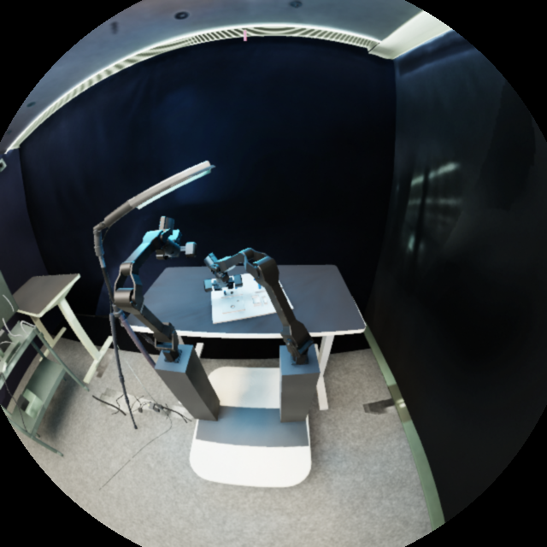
camera depth of the light stand at [110, 218]:
2.1 feet.
camera-to-cart at [56, 367] distance:
3.1 feet.
camera-to-point at [381, 186] distance:
4.6 feet.
the table at [53, 291] distance from the light stand at [110, 218]:
4.6 feet.
Euclidean the cart at [56, 367]–the point at [278, 161]:
8.1 feet.
real distance the point at [371, 202] to the point at [223, 92]:
4.6 feet.
the point at [91, 169]–the point at [381, 186] distance:
8.3 feet.
